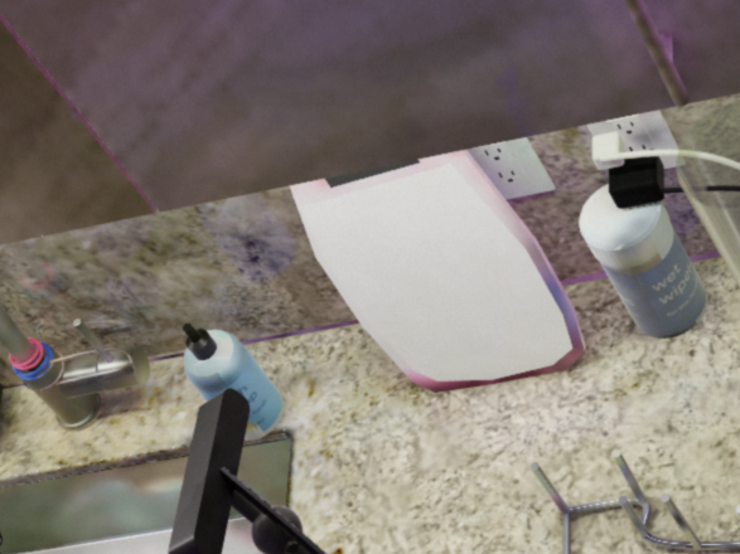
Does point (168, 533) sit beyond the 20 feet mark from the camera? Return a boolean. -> false
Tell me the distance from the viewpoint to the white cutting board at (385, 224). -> around 8.1 feet
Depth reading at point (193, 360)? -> around 8.4 feet
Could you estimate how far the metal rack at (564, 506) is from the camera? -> around 8.0 feet
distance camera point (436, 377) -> around 8.4 feet
